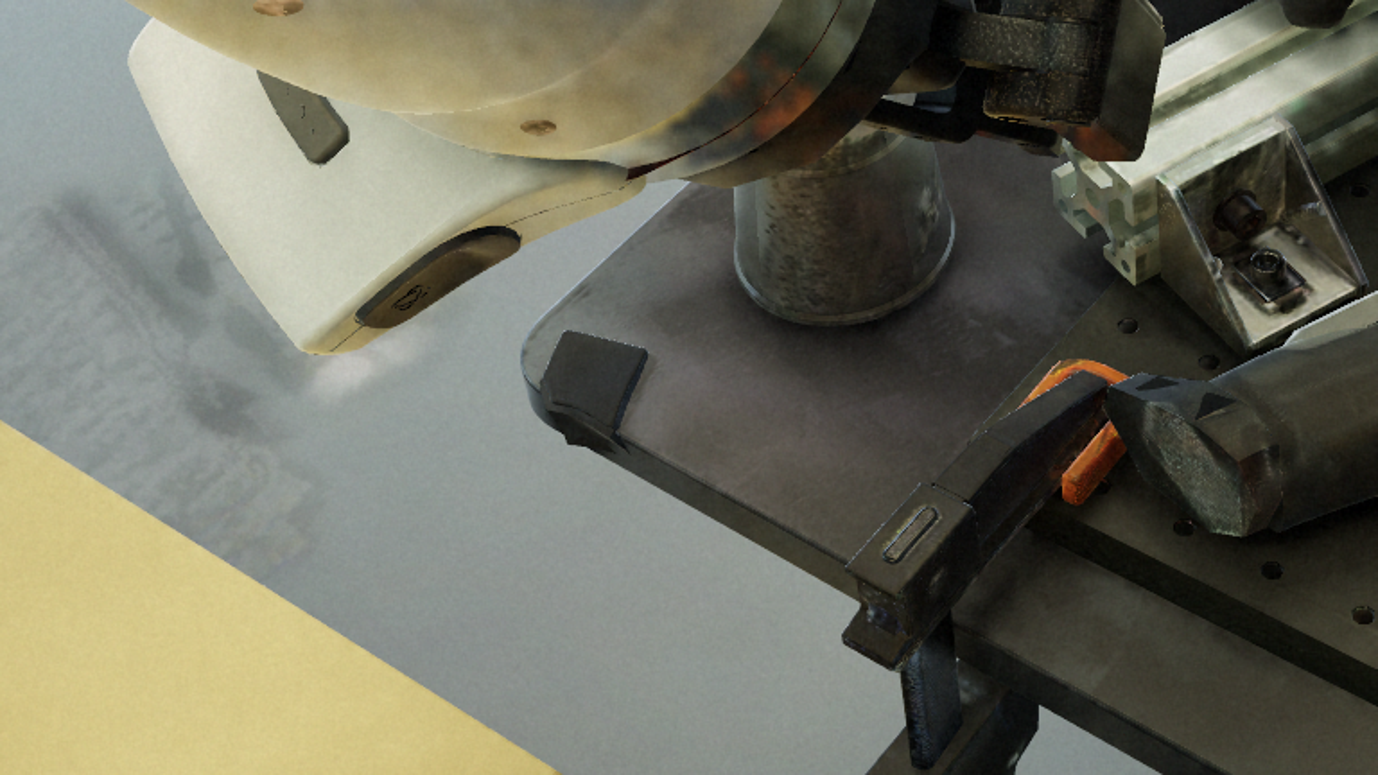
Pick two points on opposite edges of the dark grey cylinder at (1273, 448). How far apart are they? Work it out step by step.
True span ≈ 4.2 cm
Edge pixels: (1244, 364), (1299, 523)
Span in the image = √((1299 − 1244)² + (523 − 364)²) = 168 px
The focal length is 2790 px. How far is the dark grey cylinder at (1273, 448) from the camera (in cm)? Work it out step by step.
Distance = focal length × true span / span in the image = 2790 × 4.2 / 168 = 69.8 cm
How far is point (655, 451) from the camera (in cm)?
77.1
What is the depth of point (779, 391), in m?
0.779
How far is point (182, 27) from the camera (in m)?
0.345
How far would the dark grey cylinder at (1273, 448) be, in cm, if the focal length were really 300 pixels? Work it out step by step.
Distance = focal length × true span / span in the image = 300 × 4.2 / 168 = 7.5 cm
